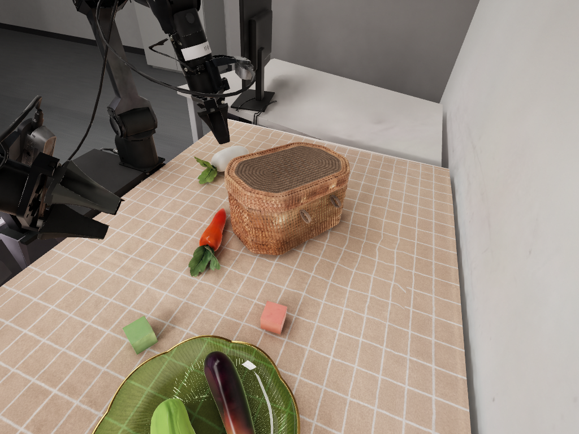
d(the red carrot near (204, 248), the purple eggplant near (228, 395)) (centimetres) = 29.1
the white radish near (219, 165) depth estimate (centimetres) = 82.7
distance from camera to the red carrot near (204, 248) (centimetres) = 61.1
